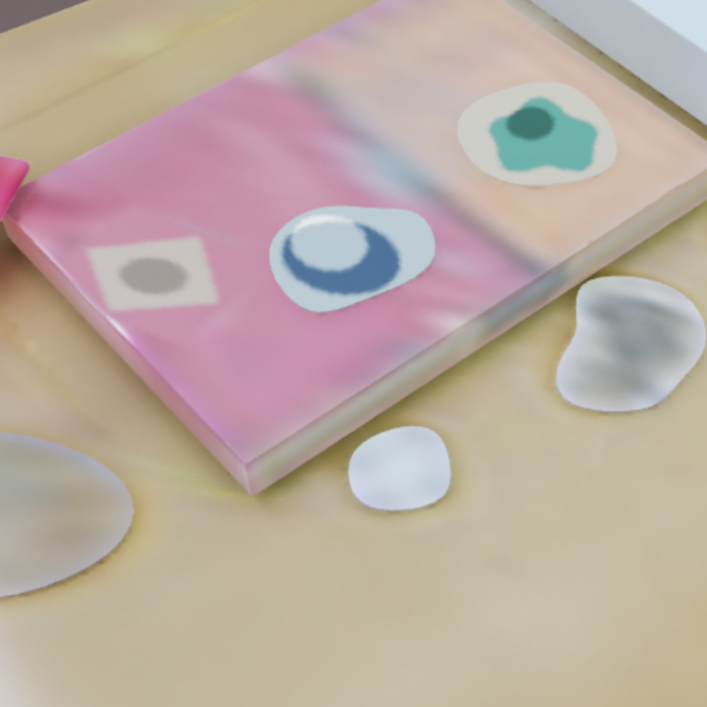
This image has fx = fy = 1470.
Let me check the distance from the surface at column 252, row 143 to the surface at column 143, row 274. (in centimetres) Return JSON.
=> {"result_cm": 7.7}
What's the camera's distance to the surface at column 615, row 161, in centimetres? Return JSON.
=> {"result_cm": 57.6}
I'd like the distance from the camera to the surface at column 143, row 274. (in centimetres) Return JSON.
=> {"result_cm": 55.1}
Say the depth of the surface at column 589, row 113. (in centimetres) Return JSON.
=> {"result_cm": 59.2}
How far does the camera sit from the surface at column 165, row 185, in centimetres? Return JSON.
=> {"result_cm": 57.9}
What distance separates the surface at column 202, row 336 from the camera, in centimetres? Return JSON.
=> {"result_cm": 53.2}
